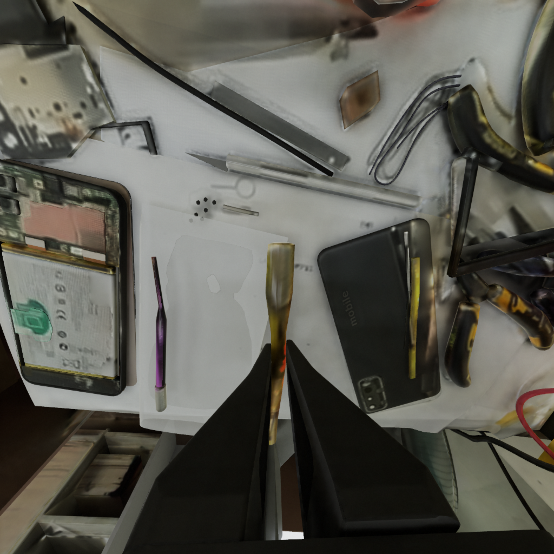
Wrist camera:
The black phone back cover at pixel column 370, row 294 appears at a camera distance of 13 cm.
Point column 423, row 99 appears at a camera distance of 10 cm.
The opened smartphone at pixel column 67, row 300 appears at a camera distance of 12 cm.
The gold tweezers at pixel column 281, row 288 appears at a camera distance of 9 cm.
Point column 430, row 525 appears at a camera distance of 3 cm.
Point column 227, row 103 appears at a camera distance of 10 cm.
